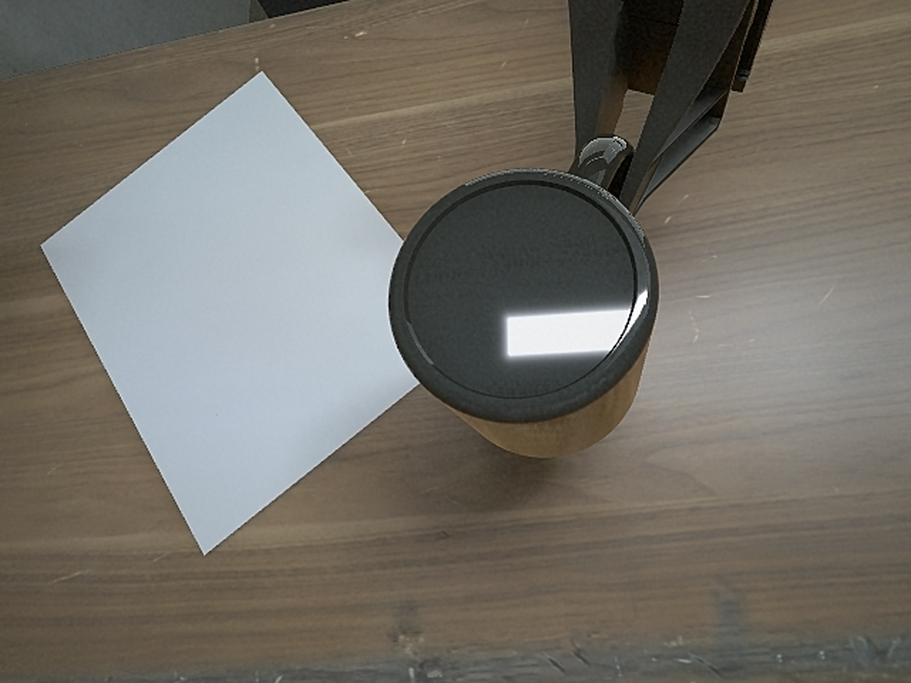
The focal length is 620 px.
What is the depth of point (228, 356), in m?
0.410
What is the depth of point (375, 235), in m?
0.412
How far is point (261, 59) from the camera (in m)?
0.480
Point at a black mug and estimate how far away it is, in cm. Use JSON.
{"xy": [510, 302], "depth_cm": 20.3}
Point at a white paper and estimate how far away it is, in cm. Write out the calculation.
Position in the image: (201, 300)
Edge pixels: (122, 400), (371, 203)
Apparent span = √((371 − 122)² + (400 − 203)²) = 318 px
Physical span ≈ 21.5 cm
Distance = focal length × physical span ÷ apparent span = 620 × 21.5 ÷ 318 = 41.9 cm
